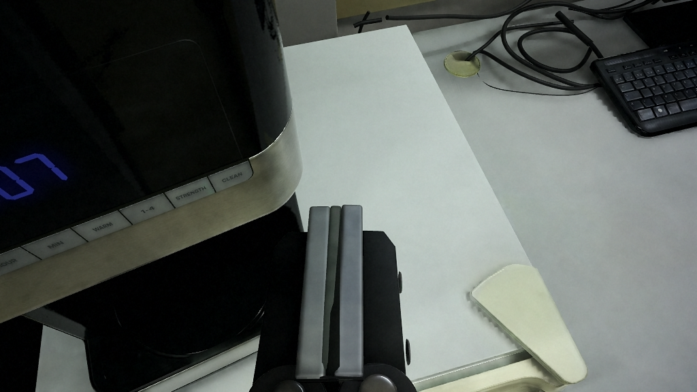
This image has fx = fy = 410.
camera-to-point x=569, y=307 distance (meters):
0.530
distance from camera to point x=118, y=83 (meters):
0.110
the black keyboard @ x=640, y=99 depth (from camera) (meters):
0.677
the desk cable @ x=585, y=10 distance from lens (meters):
0.788
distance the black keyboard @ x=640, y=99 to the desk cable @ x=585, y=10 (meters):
0.225
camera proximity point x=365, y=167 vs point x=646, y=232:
point x=365, y=167
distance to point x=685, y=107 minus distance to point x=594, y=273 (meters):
0.118
